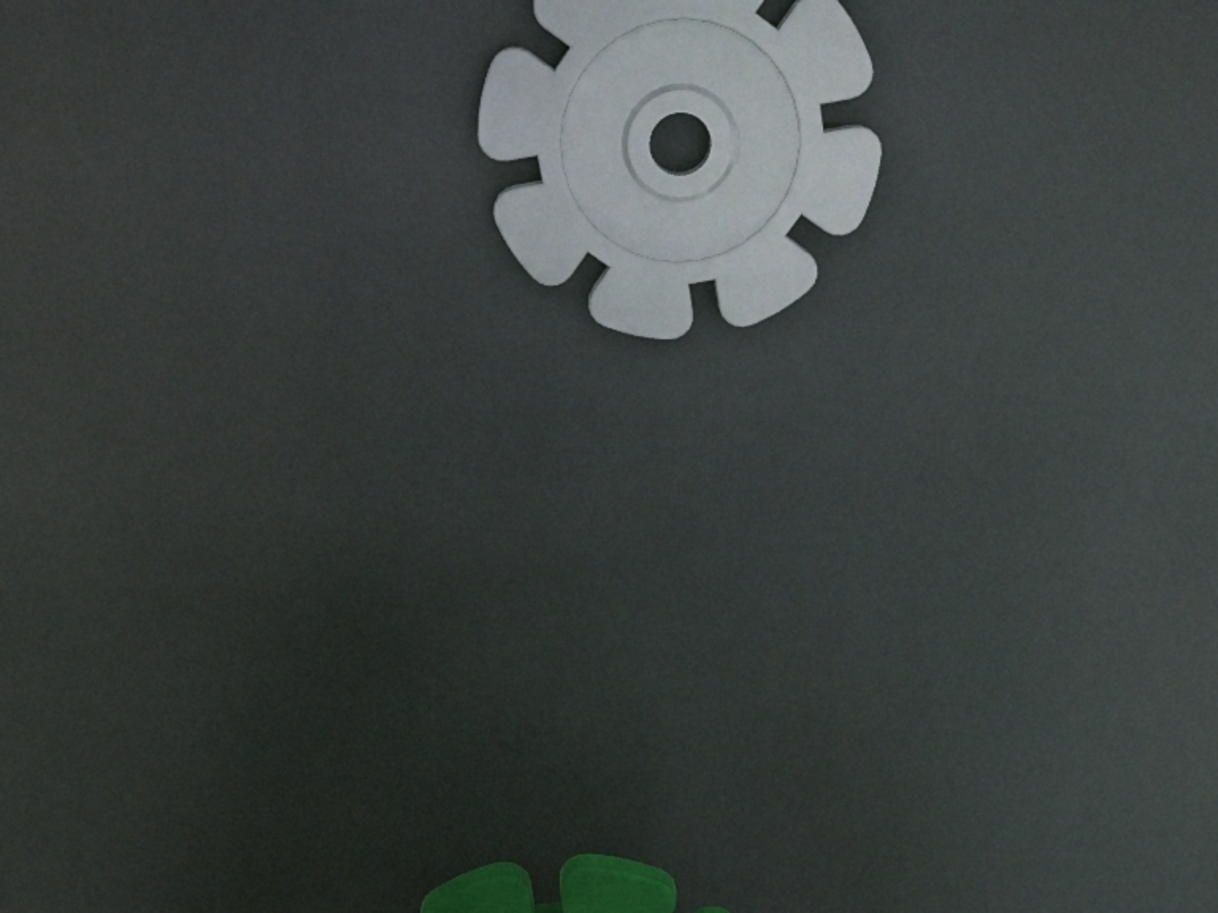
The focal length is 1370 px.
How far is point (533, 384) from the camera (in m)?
0.119
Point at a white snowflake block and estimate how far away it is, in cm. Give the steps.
Location: (755, 262)
Edge pixels: (539, 169), (878, 169)
Span in pixels = 878 - 539 = 339 px
True span: about 2.7 cm
Distance from the camera = focal length * true span / span in pixels = 1370 * 2.7 / 339 = 10.9 cm
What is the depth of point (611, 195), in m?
0.111
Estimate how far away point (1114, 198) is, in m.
0.114
